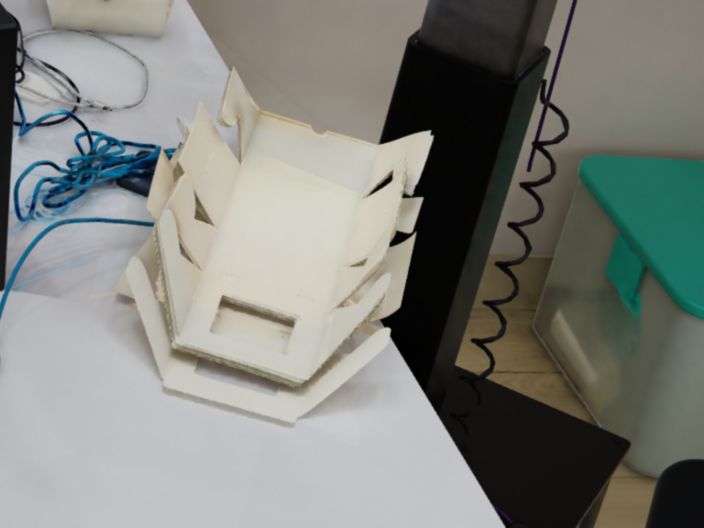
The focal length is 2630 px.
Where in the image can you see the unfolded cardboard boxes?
(274,208)

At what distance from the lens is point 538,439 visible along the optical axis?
344.2 centimetres

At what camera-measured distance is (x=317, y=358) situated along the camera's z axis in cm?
240.8

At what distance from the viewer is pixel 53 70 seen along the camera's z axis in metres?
2.809

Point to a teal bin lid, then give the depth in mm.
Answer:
(692, 228), 4119 mm

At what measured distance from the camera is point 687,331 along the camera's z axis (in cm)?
392.9

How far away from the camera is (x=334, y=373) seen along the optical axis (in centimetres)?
238.8

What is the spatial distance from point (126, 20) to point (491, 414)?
838 millimetres

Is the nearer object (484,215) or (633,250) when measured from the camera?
(484,215)

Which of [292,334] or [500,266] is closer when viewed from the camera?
[292,334]

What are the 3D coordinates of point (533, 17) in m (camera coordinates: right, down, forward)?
(0.204, -0.277, 2.956)

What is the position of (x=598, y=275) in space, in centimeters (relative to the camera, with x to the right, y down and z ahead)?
(39.0, 1.8, 415.9)

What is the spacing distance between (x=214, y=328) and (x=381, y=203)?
270mm

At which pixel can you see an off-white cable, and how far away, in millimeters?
(102, 104), 2746 millimeters

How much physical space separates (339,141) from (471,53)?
33.7cm

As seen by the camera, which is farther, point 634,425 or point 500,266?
point 634,425

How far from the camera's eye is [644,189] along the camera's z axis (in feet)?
13.779

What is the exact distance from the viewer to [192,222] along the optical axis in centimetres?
251.1

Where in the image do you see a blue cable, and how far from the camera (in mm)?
(60,170), 2566 mm

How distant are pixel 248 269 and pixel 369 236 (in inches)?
5.42

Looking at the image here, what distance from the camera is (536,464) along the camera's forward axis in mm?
3389
